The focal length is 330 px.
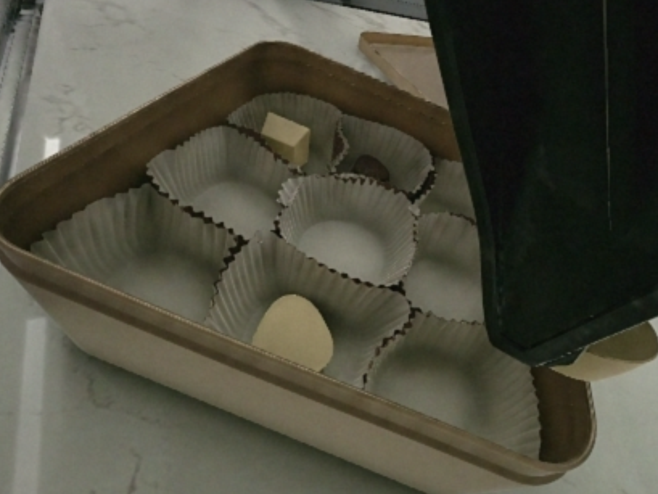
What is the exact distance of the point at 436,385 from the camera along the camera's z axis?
0.475 feet

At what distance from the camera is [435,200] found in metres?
0.234

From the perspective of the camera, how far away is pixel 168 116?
0.158 m

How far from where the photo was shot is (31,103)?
219 millimetres

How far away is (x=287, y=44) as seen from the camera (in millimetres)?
208

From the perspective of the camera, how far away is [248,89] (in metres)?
0.215

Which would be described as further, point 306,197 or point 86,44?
point 86,44

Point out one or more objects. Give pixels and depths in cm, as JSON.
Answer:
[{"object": "white paper cup", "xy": [406, 163], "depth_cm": 23.0}, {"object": "beige box", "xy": [436, 454], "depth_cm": 8.6}]

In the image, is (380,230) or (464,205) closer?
(380,230)

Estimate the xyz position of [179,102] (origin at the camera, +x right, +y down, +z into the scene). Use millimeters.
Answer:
(-64, -63, 158)

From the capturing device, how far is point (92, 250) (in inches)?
5.60

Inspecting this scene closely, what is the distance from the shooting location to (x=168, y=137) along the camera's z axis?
0.535 ft

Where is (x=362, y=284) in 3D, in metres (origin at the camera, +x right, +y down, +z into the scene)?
(0.016, 0.016, 0.141)

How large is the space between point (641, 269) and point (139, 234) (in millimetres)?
174

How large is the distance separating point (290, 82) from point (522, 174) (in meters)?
0.202

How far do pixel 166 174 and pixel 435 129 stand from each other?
0.158 metres

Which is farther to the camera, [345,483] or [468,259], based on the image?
[468,259]

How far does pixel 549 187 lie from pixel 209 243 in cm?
13.6
